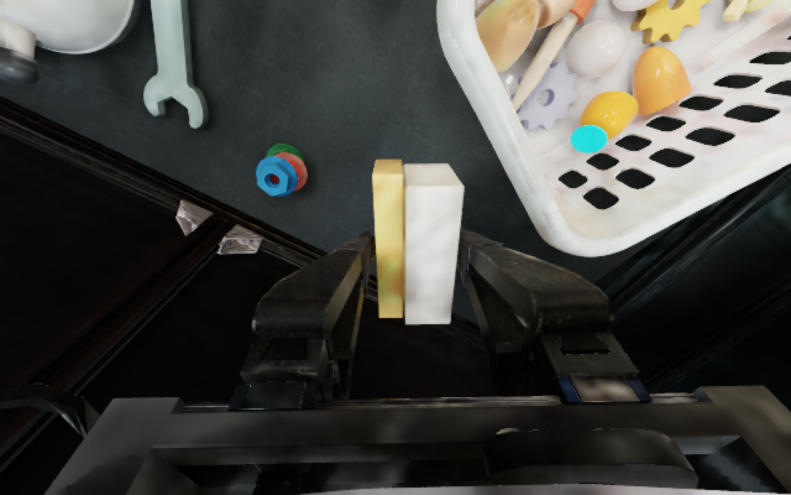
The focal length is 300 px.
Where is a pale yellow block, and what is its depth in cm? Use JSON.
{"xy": [388, 253], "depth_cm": 13.1}
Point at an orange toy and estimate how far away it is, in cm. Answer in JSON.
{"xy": [658, 72], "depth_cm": 22.2}
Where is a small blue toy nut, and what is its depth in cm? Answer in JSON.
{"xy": [284, 185], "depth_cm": 24.7}
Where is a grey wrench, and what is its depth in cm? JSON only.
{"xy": [163, 84], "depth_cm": 23.5}
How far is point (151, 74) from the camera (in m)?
0.24
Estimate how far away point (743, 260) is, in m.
0.35
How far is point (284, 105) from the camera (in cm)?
25.4
